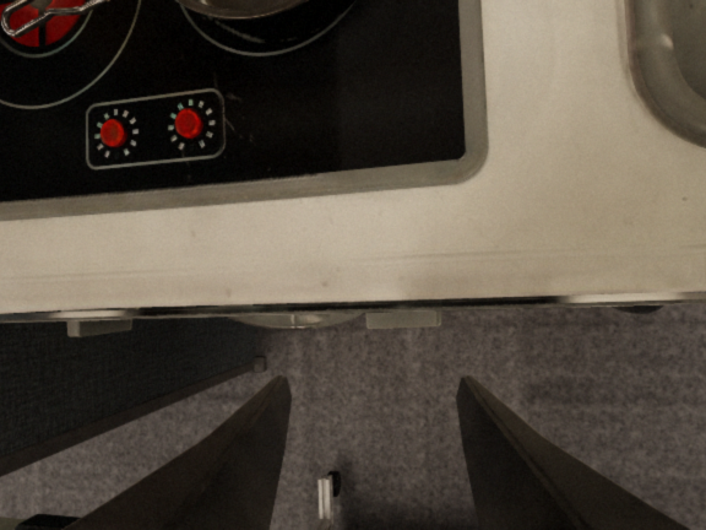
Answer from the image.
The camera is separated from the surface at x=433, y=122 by 170 mm.
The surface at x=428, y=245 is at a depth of 173 mm.
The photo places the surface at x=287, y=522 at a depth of 855 mm.
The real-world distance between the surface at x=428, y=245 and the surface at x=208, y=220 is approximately 94 mm.
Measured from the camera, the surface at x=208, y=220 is 196 mm away.
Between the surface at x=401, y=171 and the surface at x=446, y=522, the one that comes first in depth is the surface at x=401, y=171.
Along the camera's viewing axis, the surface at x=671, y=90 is 149 mm out.
